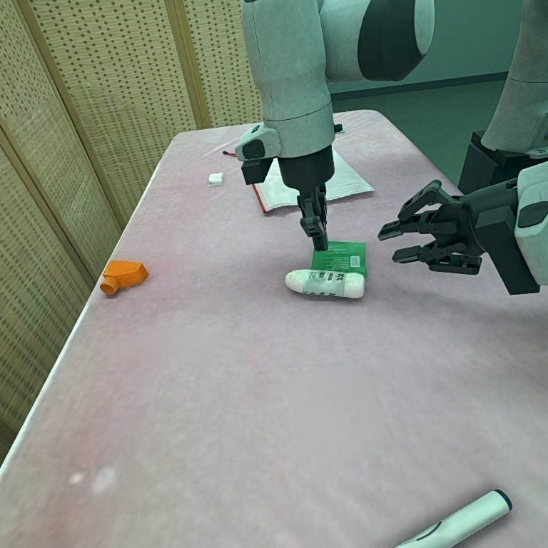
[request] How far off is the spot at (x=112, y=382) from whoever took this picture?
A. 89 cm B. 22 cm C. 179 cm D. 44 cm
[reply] D
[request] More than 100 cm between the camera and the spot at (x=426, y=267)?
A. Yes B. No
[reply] B
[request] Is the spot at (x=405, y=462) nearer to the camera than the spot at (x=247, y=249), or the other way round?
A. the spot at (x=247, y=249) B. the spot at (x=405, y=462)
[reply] B
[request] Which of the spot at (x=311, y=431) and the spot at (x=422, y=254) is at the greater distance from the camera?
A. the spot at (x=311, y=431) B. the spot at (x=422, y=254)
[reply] B
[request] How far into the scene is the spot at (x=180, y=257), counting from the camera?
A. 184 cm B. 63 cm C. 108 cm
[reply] B
